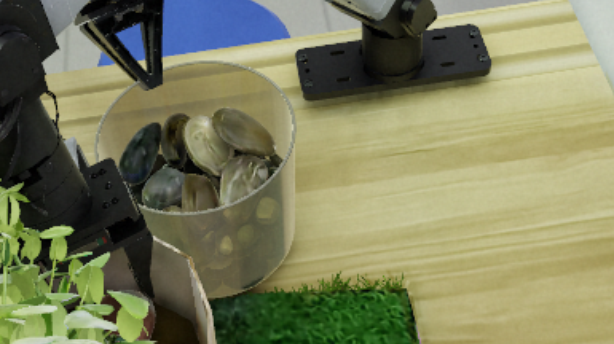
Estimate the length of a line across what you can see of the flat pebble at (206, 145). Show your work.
Physical size ~ 5.3 cm
Edges: (188, 121), (223, 168)
Size in the image = sqrt((223 - 188)**2 + (168 - 121)**2) = 59 px
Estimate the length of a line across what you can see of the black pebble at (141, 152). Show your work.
Physical size ~ 2.9 cm
Edges: (126, 146), (156, 158)
Size in the image = sqrt((156 - 126)**2 + (158 - 146)**2) = 32 px
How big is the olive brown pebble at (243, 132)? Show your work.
Physical size ~ 6.4 cm
Edges: (212, 117), (275, 148)
Size in the image = sqrt((275 - 212)**2 + (148 - 117)**2) = 70 px
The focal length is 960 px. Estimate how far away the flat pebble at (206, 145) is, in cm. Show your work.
Distance from the camera = focal length * physical size / size in the image = 960 * 5.3 / 59 = 86.2 cm
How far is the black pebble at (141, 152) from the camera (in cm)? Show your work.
Distance from the camera = focal length * physical size / size in the image = 960 * 2.9 / 32 = 87.0 cm
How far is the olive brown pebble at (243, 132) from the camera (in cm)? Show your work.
Distance from the camera = focal length * physical size / size in the image = 960 * 6.4 / 70 = 87.8 cm
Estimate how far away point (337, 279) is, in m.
0.858
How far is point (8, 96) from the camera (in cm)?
52.2
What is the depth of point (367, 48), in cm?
97.4
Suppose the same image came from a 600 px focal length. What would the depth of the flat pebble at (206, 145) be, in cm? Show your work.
Distance from the camera = focal length * physical size / size in the image = 600 * 5.3 / 59 = 53.9 cm
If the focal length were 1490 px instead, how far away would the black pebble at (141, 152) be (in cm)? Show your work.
Distance from the camera = focal length * physical size / size in the image = 1490 * 2.9 / 32 = 135.0 cm
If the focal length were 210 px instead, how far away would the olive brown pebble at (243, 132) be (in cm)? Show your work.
Distance from the camera = focal length * physical size / size in the image = 210 * 6.4 / 70 = 19.2 cm
